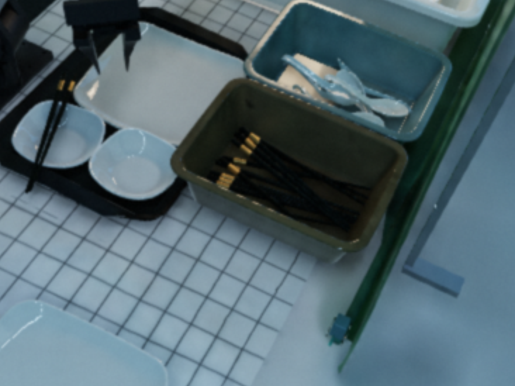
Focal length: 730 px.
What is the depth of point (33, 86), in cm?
118.8
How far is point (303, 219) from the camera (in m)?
1.106
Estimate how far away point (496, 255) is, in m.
1.132
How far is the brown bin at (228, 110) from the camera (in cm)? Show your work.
Real size ≈ 30.6 cm
Edges: (194, 124), (384, 213)
Size in pixels = √((384 − 194)² + (213 − 124)²) = 210 px
Distance = focal length × real size ÷ size in pixels = 730 × 30.6 ÷ 210 = 106.4 cm
